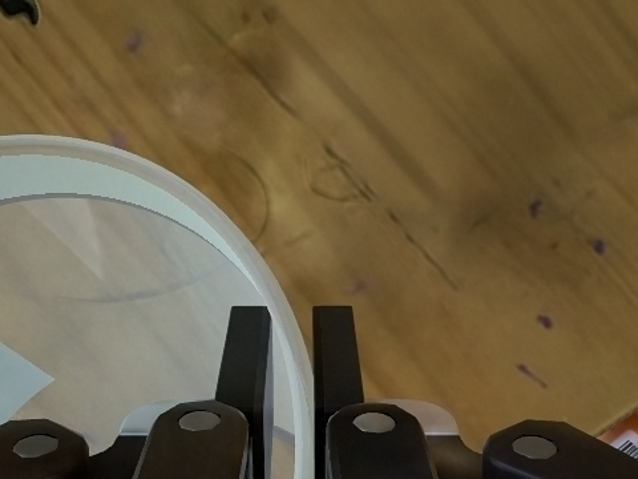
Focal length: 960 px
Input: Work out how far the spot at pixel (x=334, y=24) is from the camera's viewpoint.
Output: 329 mm.
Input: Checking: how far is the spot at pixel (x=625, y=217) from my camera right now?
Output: 326 mm.
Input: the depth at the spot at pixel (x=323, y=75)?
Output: 334 mm.
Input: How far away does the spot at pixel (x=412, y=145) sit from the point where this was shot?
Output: 334 mm.
